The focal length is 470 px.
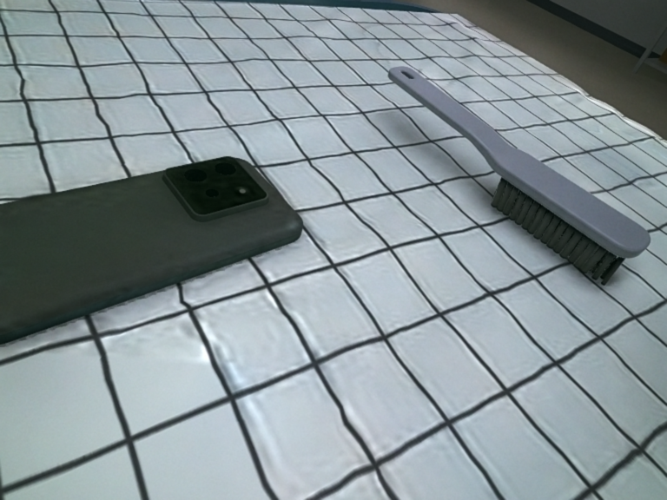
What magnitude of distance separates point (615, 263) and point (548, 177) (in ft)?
0.21

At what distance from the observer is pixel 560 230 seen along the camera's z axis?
0.946ft

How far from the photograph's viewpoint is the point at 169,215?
0.771 feet

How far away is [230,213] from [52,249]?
8.2 cm

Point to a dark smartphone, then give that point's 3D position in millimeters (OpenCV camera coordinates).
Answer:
(202,220), at (-65, -15, 236)

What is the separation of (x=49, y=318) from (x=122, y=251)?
43 millimetres

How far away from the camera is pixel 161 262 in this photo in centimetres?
21.2

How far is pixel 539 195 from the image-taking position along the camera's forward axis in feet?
0.94

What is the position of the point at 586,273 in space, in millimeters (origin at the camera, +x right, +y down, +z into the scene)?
(154, 14, 287)

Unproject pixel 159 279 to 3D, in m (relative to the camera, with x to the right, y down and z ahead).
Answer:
(-0.076, 0.013, 0.205)

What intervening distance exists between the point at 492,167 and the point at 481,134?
2.8 centimetres

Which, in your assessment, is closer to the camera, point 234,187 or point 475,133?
point 234,187

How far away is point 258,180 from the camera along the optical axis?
0.893 feet

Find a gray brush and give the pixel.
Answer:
(517,196)

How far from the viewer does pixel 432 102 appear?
0.33m

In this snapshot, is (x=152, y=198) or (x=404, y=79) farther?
(x=404, y=79)

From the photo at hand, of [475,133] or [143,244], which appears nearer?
[143,244]

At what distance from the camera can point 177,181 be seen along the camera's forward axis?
0.25 metres

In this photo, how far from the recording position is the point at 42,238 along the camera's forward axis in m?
0.21
